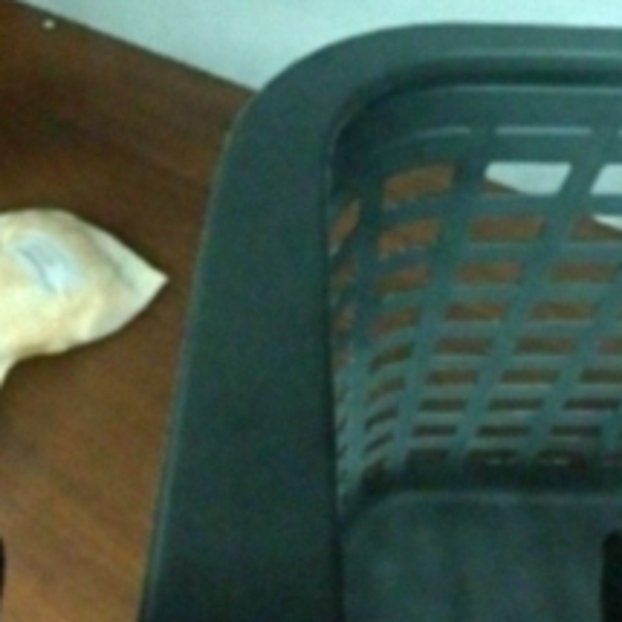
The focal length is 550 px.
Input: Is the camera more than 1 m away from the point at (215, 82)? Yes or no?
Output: no
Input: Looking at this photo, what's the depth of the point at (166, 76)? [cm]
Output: Estimated at 56.5 cm.
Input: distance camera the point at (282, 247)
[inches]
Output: I'd say 3.8 in.
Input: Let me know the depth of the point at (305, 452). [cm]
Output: The camera is 7.9 cm from the point at (305, 452).
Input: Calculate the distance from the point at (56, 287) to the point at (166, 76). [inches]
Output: Somewhere around 12.1 in.
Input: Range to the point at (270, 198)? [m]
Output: It's 0.102 m away.
